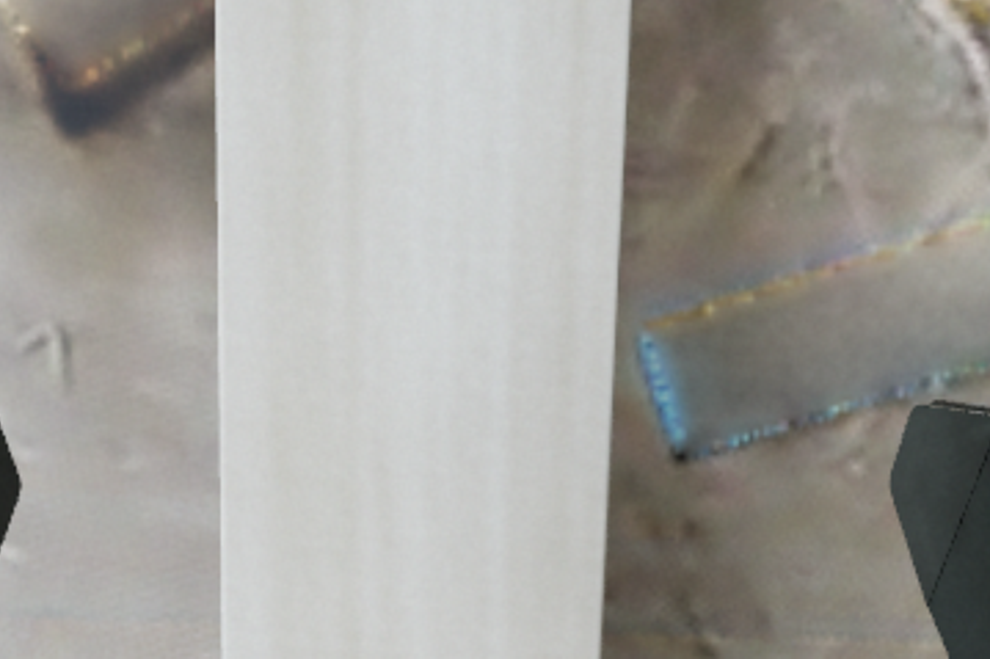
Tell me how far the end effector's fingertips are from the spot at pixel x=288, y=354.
Approximately 2.9 inches.
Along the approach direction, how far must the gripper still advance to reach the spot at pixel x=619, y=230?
Approximately 2.4 inches.
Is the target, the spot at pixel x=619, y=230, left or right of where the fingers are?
Right.
